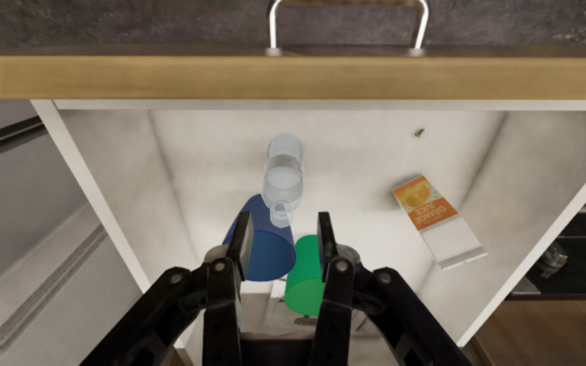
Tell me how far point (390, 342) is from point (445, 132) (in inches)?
9.05

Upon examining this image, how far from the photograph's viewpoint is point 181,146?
0.258m

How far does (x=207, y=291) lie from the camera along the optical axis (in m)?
0.099

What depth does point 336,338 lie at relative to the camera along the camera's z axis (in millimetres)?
80

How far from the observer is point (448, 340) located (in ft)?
0.270

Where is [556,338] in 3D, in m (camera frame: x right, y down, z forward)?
(0.385, 0.227, 0.341)

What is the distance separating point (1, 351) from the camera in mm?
216

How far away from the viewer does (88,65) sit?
104 millimetres

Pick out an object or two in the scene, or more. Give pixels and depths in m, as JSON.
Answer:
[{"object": "small clear bottle", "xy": [286, 148], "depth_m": 0.219}]

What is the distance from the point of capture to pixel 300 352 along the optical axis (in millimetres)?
83

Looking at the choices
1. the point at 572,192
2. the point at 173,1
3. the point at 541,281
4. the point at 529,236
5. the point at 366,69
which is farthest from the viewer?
the point at 173,1

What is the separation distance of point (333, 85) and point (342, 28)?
0.855m

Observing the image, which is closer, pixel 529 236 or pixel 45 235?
pixel 529 236

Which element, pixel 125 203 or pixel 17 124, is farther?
pixel 17 124

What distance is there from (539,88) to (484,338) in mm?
390

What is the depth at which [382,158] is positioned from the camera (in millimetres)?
268

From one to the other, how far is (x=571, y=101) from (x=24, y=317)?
0.490 meters

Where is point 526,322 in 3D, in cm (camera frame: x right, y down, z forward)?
(35.9, 21.5, 35.9)
